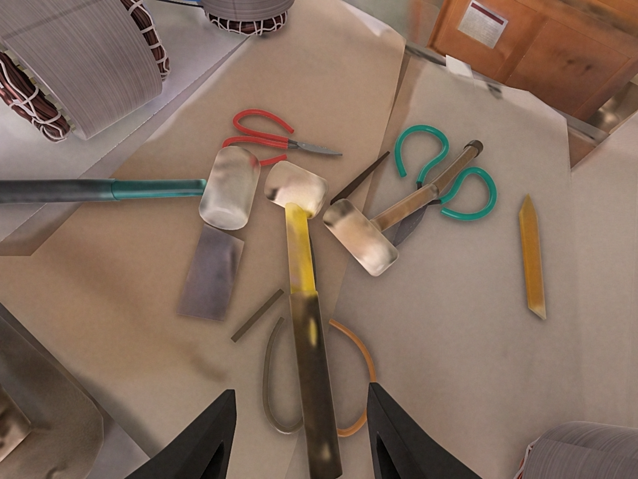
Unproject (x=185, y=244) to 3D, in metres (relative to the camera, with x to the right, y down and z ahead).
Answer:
(-0.142, 0.006, 0.309)

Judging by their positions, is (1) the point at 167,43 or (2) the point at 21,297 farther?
(1) the point at 167,43

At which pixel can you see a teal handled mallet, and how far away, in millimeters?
(233,172), 296 millimeters

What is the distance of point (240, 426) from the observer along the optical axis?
0.244m

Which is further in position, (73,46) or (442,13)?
(442,13)

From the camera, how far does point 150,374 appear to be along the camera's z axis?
25.4 cm

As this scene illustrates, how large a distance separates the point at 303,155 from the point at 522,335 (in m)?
0.324

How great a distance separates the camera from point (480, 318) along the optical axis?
0.310 m

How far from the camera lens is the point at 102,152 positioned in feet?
1.157

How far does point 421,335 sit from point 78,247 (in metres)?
0.362

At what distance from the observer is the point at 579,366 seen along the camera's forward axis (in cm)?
29.8

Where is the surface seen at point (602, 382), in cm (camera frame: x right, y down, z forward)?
(28.2, 14.2, 28.9)

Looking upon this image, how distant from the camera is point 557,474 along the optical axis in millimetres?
203

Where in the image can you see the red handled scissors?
[322,150]

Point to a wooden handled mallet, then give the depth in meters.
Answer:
(350, 231), 0.297 meters

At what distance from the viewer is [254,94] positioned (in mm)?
420

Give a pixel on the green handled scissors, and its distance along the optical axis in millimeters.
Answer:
(401,230), 337 millimeters

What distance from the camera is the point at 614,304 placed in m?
0.323

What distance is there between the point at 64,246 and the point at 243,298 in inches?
7.51

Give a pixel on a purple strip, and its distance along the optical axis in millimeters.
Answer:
(198, 291), 286 millimeters

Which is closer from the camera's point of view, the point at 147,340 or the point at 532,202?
the point at 147,340

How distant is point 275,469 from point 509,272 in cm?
31.4
